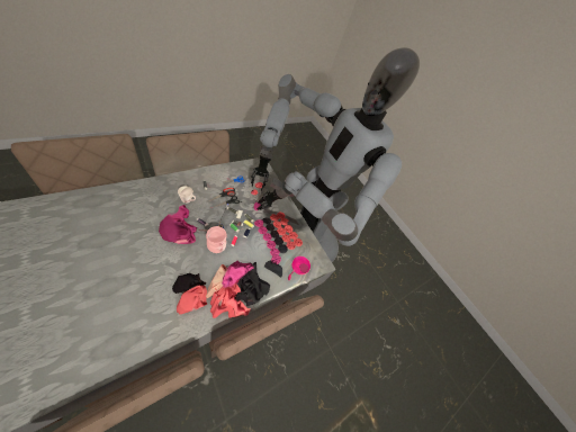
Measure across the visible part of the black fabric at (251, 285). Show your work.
Actual span ≈ 12.8 cm
Edges: (241, 277), (263, 296)
Span in the image = sqrt((263 - 241)^2 + (296 - 277)^2) = 29 px
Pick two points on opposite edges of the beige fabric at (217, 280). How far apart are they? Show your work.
Actual span ≈ 14.5 cm
Edges: (210, 296), (225, 266)
Span in the image = sqrt((225 - 210)^2 + (296 - 266)^2) = 34 px
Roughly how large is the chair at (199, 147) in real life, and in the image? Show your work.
Actual span ≈ 43.9 cm
Edges: (150, 157), (229, 142)
Span in the image = sqrt((229 - 150)^2 + (157 - 142)^2) = 80 px
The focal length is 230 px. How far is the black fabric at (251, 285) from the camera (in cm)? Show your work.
Depth = focal length * actual span / span in the image = 230 * 12.8 / 29 = 101.5 cm
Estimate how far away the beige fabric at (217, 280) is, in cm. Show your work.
Depth = focal length * actual span / span in the image = 230 * 14.5 / 34 = 98.1 cm
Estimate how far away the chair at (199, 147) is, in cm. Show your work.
Depth = focal length * actual span / span in the image = 230 * 43.9 / 80 = 126.2 cm
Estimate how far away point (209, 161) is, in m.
1.458
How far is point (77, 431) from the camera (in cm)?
58.3
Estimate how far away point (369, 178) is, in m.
0.986
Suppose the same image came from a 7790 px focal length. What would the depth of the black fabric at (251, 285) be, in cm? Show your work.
Depth = focal length * actual span / span in the image = 7790 * 12.8 / 29 = 3438.3 cm
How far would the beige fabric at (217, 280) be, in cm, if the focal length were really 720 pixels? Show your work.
Depth = focal length * actual span / span in the image = 720 * 14.5 / 34 = 307.1 cm
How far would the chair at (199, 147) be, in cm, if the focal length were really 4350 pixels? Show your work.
Depth = focal length * actual span / span in the image = 4350 * 43.9 / 80 = 2387.1 cm
